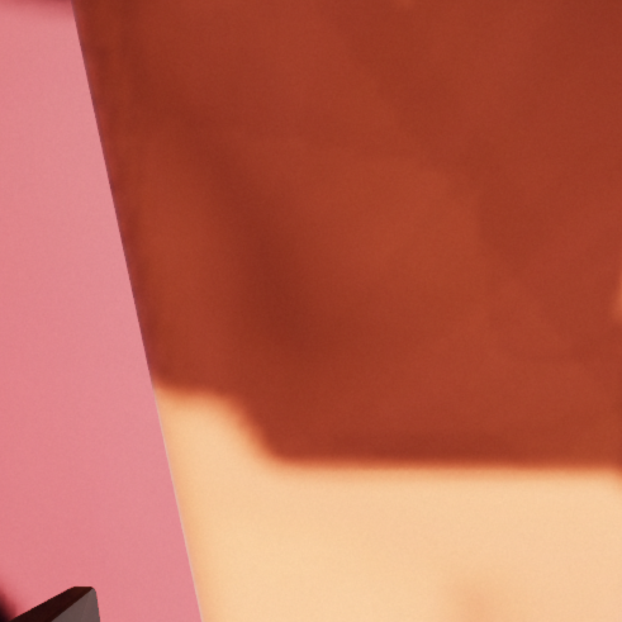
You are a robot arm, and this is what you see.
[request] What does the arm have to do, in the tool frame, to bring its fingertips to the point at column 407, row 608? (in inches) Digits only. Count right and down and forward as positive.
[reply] -0.2, 0.6, 0.9
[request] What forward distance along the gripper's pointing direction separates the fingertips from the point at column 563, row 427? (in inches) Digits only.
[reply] 0.5
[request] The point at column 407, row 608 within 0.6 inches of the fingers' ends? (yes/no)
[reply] No.
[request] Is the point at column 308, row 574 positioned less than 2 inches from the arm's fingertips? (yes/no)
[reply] Yes.
